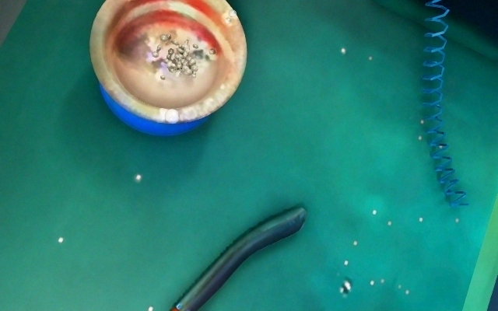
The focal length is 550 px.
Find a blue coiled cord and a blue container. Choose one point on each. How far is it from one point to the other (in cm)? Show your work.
Blue coiled cord: pixel (433, 35), depth ≈ 33.7 cm
Blue container: pixel (198, 49), depth ≈ 34.0 cm
Offset in the image plane ≈ 14.5 cm
Depth offset = 34.0 - 33.7 = 0.3 cm
Total distance = sqrt(offset in the image plane^2 + depth offset^2) = sqrt(14.5^2 + 0.3^2) = 14.5 cm
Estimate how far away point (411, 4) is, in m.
0.380
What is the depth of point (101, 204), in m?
0.336
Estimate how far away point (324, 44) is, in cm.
38.2
